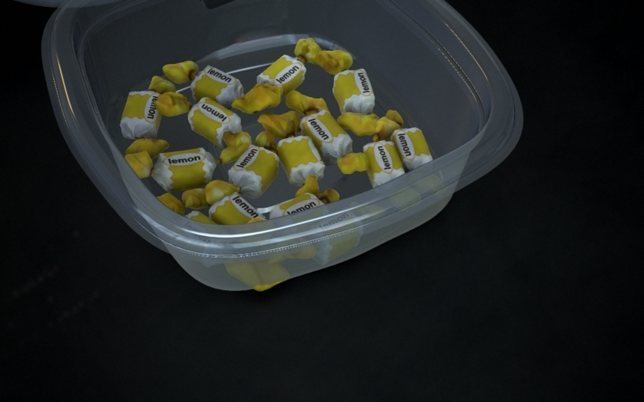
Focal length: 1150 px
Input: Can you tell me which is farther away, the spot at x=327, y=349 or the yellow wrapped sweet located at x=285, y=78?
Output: The yellow wrapped sweet located at x=285, y=78.
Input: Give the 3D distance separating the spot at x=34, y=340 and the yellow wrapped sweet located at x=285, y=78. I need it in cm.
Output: About 16.4 centimeters.
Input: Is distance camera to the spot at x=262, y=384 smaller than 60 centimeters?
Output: Yes.
